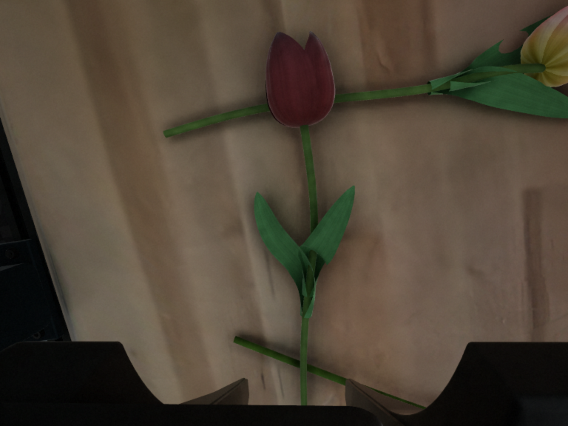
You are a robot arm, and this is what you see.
**Is the point at [565, 322] at a shallower depth than the pink tulip flower at [532, 59]?
A. No
B. Yes**
A.

**Estimate the true distance between the point at [467, 126] and the point at [276, 347].
A. 313 millimetres
B. 192 millimetres**
B.

**Compare the depth of the point at [467, 126] and the dark red tulip flower at [306, 100]; which is closer to the camera?
A. the dark red tulip flower at [306, 100]
B. the point at [467, 126]**
A.

**How far does the camera sit from the point at [73, 229]?
A. 305 millimetres
B. 201 millimetres**
B.

**Using depth, how far is the dark red tulip flower at [306, 100] from the pink tulip flower at [532, 59]?
A. 82 millimetres
B. 123 millimetres**
B.

